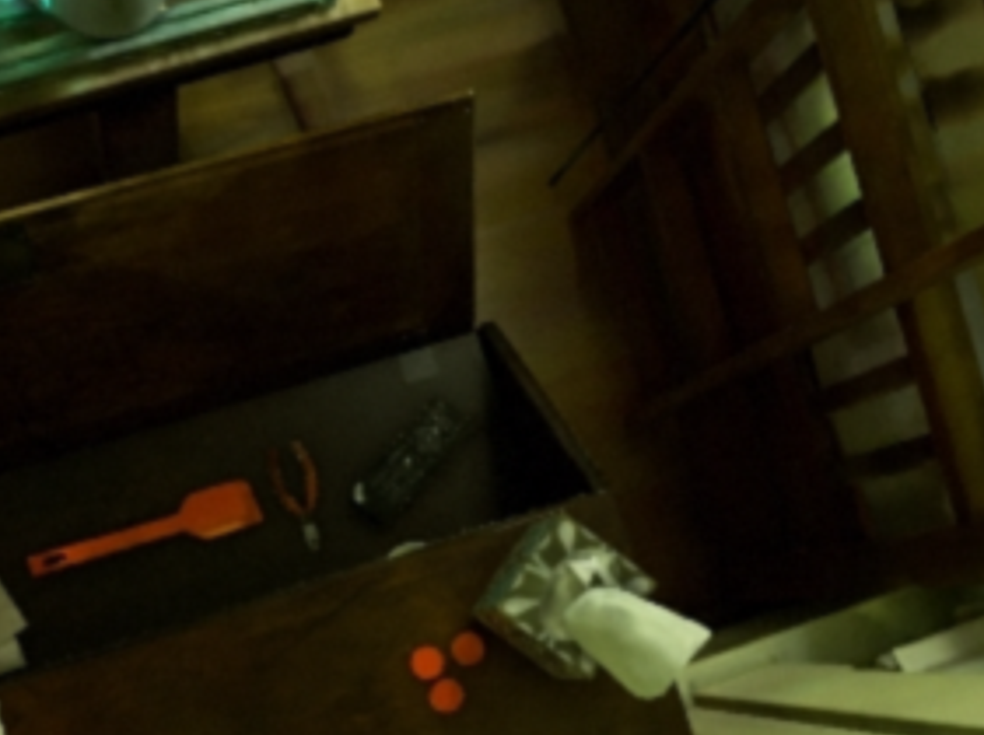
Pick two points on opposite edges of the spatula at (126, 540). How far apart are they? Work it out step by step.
Actual size ~ 26.1 cm
Edges: (32, 572), (255, 498)
Size in pixels = sqrt((255 - 32)**2 + (572 - 498)**2) = 235 px
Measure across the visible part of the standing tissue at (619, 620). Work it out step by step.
Actual size ~ 10.7 cm
Edges: (585, 594), (679, 668)
Size in pixels = sqrt((679 - 585)**2 + (668 - 594)**2) = 120 px
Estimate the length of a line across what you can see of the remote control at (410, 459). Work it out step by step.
Actual size ~ 16.1 cm
Edges: (364, 511), (456, 409)
Size in pixels = sqrt((456 - 364)**2 + (511 - 409)**2) = 137 px
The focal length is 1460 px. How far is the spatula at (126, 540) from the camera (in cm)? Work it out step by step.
Distance from the camera = focal length * actual size / size in pixels = 1460 * 26.1 / 235 = 162.2 cm
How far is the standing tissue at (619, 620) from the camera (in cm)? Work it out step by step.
Distance from the camera = focal length * actual size / size in pixels = 1460 * 10.7 / 120 = 130.2 cm
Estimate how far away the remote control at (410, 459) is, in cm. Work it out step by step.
Distance from the camera = focal length * actual size / size in pixels = 1460 * 16.1 / 137 = 171.6 cm
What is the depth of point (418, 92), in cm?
256.1
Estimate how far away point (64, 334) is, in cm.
149.6
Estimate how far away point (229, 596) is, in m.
1.66
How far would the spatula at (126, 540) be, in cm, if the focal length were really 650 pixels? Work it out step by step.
Distance from the camera = focal length * actual size / size in pixels = 650 * 26.1 / 235 = 72.2 cm
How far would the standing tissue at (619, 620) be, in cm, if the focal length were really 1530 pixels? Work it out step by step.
Distance from the camera = focal length * actual size / size in pixels = 1530 * 10.7 / 120 = 136.4 cm
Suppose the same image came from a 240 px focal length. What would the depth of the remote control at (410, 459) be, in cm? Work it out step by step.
Distance from the camera = focal length * actual size / size in pixels = 240 * 16.1 / 137 = 28.2 cm
